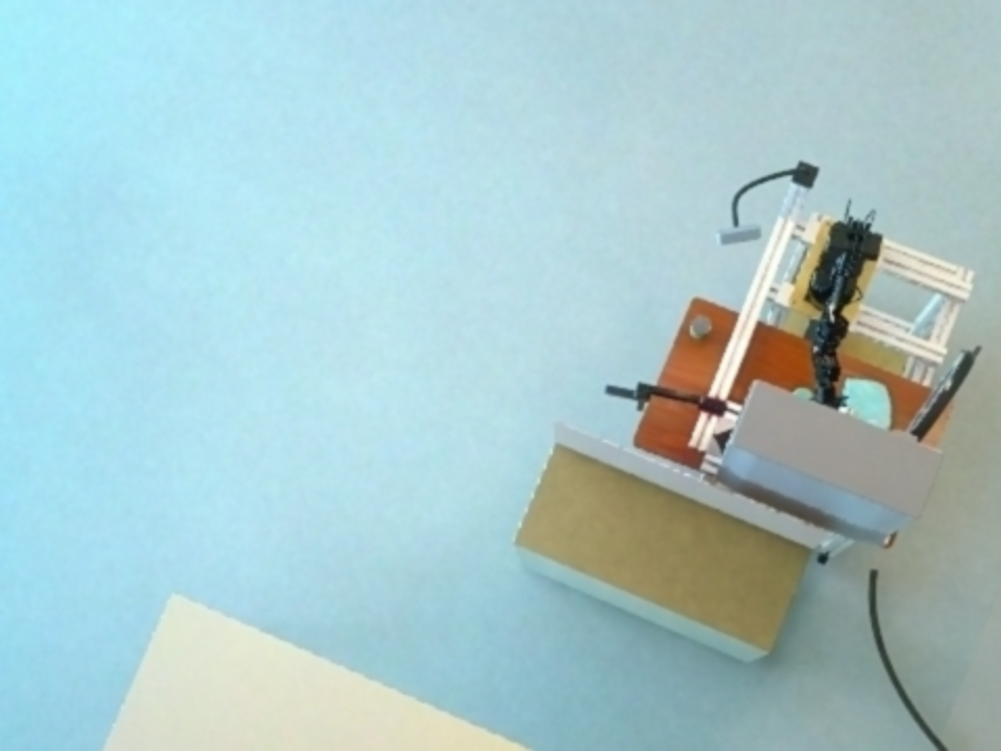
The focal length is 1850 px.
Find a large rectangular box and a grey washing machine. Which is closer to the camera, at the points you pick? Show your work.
Large rectangular box: at (628, 558), depth ≈ 423.9 cm
Grey washing machine: at (803, 480), depth ≈ 367.0 cm
Comparison: 367.0 < 423.9
Closer: grey washing machine
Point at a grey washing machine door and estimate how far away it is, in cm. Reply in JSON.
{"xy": [941, 399], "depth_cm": 373.0}
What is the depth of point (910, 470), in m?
3.571
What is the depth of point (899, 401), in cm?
407.6
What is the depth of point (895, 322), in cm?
472.1
